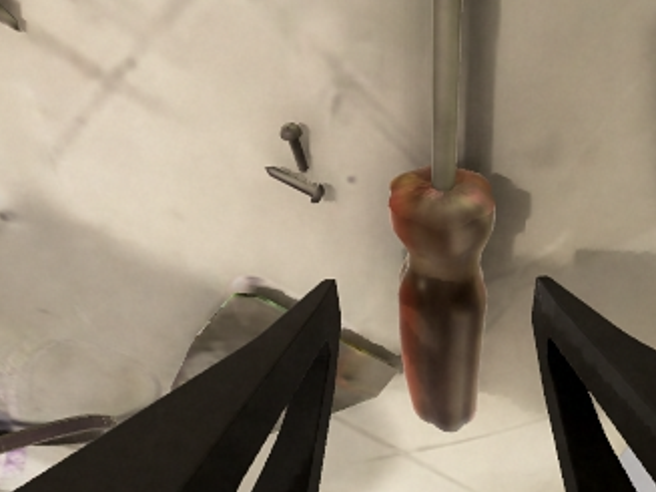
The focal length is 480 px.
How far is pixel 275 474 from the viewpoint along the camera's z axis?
10.0 cm

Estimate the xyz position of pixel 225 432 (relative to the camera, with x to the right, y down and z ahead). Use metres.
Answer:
(-0.011, 0.022, 0.063)

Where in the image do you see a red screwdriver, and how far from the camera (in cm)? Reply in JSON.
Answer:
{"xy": [430, 298], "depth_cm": 12.3}

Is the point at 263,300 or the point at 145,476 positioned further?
the point at 263,300

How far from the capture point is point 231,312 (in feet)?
0.55

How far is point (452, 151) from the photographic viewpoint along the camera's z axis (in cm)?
9.7

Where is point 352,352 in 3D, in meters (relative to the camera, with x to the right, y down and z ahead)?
(0.012, 0.037, 0.175)

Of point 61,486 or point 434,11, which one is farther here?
point 434,11

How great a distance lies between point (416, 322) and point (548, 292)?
0.141 feet

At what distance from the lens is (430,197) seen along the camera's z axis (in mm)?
103

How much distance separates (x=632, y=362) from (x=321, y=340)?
59 millimetres

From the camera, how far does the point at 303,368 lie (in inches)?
3.64

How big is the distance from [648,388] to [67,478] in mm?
70

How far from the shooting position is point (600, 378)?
0.07m

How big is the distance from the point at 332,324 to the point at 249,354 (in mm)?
34

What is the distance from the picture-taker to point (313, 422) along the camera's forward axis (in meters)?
0.10

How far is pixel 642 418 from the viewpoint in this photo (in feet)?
0.19
